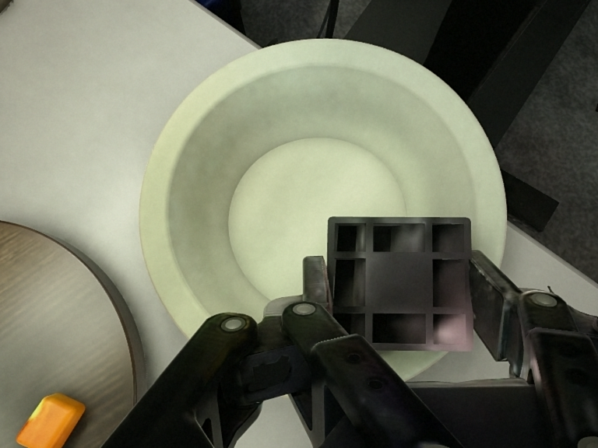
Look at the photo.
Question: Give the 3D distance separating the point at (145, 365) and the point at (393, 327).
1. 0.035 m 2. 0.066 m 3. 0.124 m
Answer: 3. 0.124 m

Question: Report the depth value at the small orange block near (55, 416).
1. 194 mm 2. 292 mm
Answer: 1. 194 mm

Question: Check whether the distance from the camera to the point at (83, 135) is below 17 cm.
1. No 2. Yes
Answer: 1. No

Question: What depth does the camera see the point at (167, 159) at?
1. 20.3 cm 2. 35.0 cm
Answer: 1. 20.3 cm

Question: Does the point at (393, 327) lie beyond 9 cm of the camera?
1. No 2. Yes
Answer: 2. Yes

